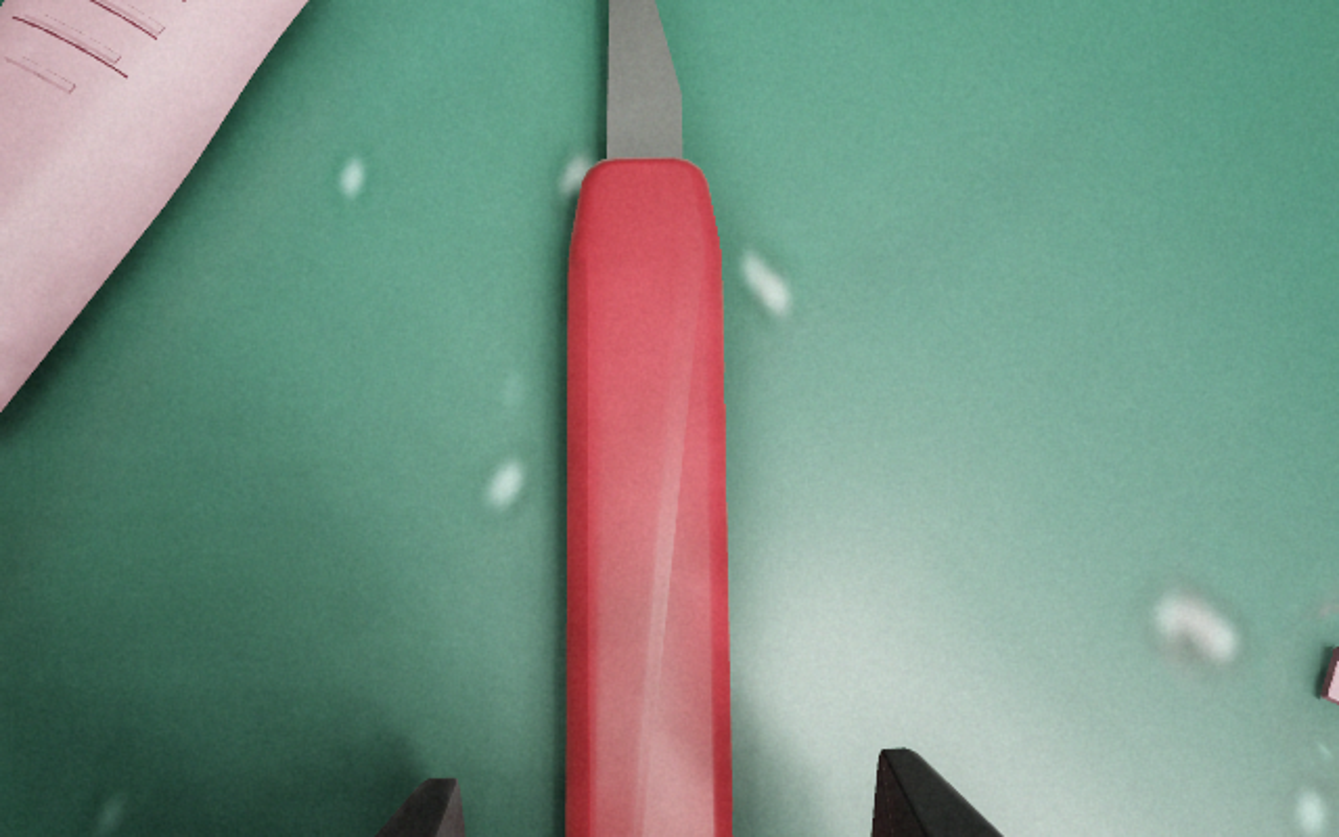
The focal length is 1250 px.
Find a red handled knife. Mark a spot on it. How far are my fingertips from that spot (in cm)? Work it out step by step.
Where the fingertips would meet: at (668, 818), depth ≈ 11.3 cm
Red handled knife: at (666, 609), depth ≈ 13.0 cm
Ahead = object depth - fingertip depth = 13.0 - 11.3 = 1.7 cm
Right of the fingertips ≈ 0.0 cm
Down from the fingertips ≈ -1.6 cm
Straight-line distance = sqrt(ahead^2 + right^2 + down^2) = sqrt(1.7^2 + 0.0^2 + (-1.6)^2) = 2.3 cm
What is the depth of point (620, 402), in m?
0.135
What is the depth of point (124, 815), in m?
0.131
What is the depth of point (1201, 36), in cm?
15.8
